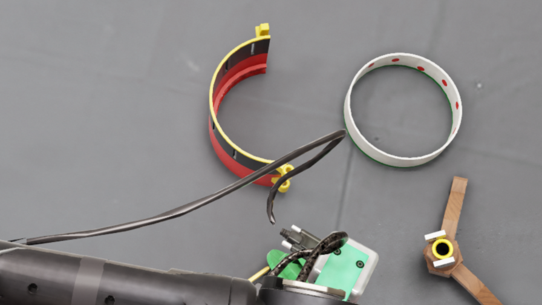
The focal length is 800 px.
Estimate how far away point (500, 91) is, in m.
0.941
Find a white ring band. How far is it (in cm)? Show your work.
Location: (418, 64)
Edge pixels: (380, 163), (425, 58)
Span in the image = √((425 - 380)² + (163 - 58)²) = 114 px
Real span ≈ 13.4 cm
Distance from the camera = focal length · real span / span in the image = 800 · 13.4 / 114 = 94.0 cm
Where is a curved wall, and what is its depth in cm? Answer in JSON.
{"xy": [224, 149], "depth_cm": 85.2}
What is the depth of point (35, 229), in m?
0.869
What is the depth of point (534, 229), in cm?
88.6
